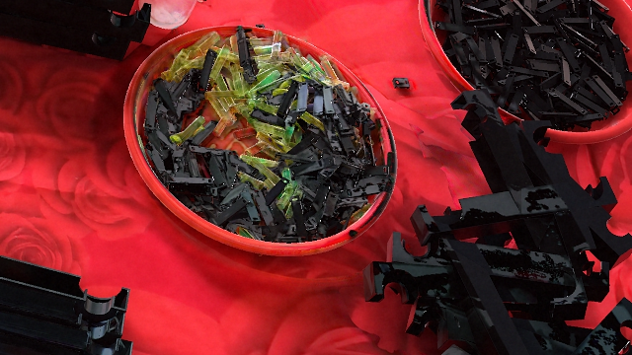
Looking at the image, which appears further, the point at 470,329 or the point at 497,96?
the point at 497,96

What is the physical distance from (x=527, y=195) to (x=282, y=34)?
27.5 centimetres

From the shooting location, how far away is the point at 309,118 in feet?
5.729

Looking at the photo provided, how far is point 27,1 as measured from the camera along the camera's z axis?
5.595ft

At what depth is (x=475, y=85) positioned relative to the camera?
6.226ft

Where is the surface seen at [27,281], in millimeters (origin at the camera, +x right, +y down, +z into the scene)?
(-236, 85, 1586)

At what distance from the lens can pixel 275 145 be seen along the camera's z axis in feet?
5.730

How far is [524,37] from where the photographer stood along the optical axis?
76.02 inches

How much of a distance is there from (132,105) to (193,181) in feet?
0.293

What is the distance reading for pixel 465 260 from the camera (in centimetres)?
169.2

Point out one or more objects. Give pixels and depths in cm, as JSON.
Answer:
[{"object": "black plastic holder", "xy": [98, 308], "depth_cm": 158.3}, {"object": "black clip", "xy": [277, 120], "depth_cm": 175.2}, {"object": "yellow-green stick", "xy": [209, 94], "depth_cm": 175.7}]

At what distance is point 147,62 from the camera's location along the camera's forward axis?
5.702 ft

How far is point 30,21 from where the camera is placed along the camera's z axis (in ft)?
5.651

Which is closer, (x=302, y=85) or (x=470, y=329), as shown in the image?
(x=470, y=329)

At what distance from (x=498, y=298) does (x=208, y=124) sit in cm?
30.4

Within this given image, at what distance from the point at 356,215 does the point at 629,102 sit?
0.374 metres

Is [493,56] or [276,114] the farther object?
[493,56]

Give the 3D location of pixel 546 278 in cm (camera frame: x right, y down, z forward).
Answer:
(20.2, 8.9, 170.0)
